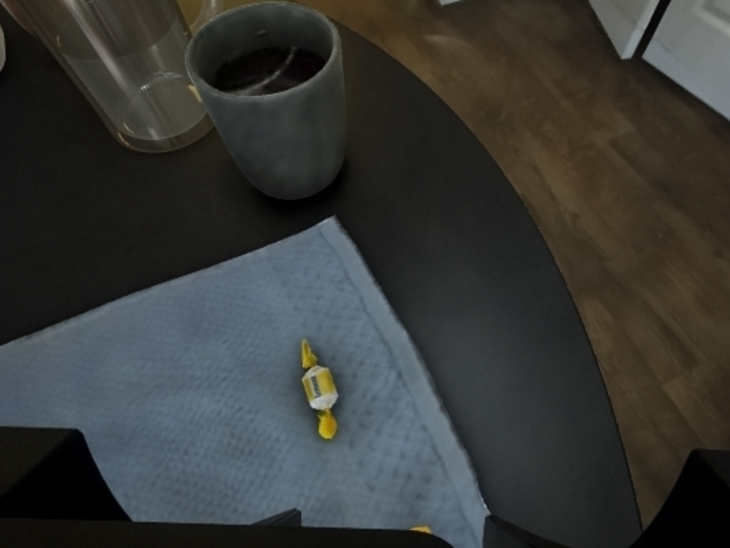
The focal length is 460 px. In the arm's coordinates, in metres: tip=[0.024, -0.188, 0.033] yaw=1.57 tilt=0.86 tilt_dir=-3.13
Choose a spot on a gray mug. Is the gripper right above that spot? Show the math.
Gray mug: at (273, 134)
Spot straight below the gripper: (397, 522)
Error right in the picture ≈ -0.079 m
Error up in the picture ≈ 0.188 m
Picture right, in the arm's axes = (cos(yaw), sin(yaw)) = (cos(1.57), sin(1.57)) = (0.001, 1.000)
Picture up, in the arm's axes = (-sin(yaw), cos(yaw)) = (-1.000, 0.001)
Move = error right * picture right + error up * picture up = -0.079 * (0.001, 1.000) + 0.188 * (-1.000, 0.001) = (-0.188, -0.079) m
Goal = tip + move = (0.024, -0.188) + (-0.188, -0.079) = (-0.164, -0.267) m
Distance to move = sqrt((-0.188)^2 + (-0.079)^2) = 0.204 m
Lined up (within 0.02 m)? 0.204 >= 0.02, so no
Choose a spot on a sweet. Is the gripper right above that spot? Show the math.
Sweet: at (321, 384)
Spot straight below the gripper: (397, 522)
Error right in the picture ≈ -0.045 m
Error up in the picture ≈ 0.063 m
Picture right, in the arm's axes = (cos(yaw), sin(yaw)) = (cos(1.57), sin(1.57)) = (0.001, 1.000)
Picture up, in the arm's axes = (-sin(yaw), cos(yaw)) = (-1.000, 0.001)
Move = error right * picture right + error up * picture up = -0.045 * (0.001, 1.000) + 0.063 * (-1.000, 0.001) = (-0.063, -0.045) m
Goal = tip + move = (0.024, -0.188) + (-0.063, -0.045) = (-0.039, -0.233) m
Distance to move = sqrt((-0.063)^2 + (-0.045)^2) = 0.077 m
Lined up (within 0.02 m)? 0.077 >= 0.02, so no
